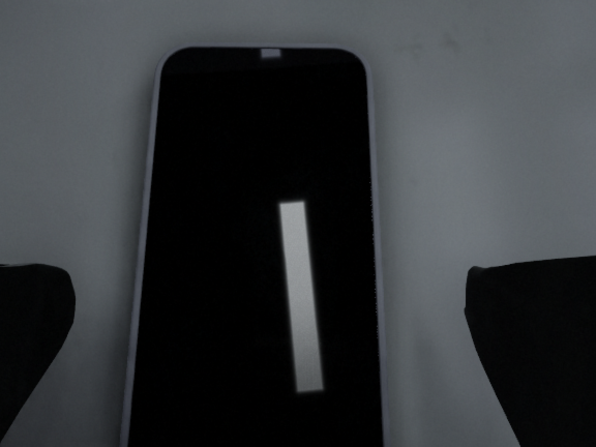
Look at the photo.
Could you tell me how far apart the surface at 127,161 and the phone seen at 258,169 really are?
1. 2.8 centimeters
2. 4.7 centimeters

2. 4.7 centimeters

camera to the surface at 578,95 distance pls
1. 17.4 centimeters
2. 11.7 centimeters

1. 17.4 centimeters

Report the depth value at the phone seen at 258,169.
1. 7.1 centimeters
2. 15.2 centimeters

2. 15.2 centimeters

Quick one: the surface at 108,114 or the surface at 291,442, which is farther out from the camera?
1. the surface at 108,114
2. the surface at 291,442

1. the surface at 108,114

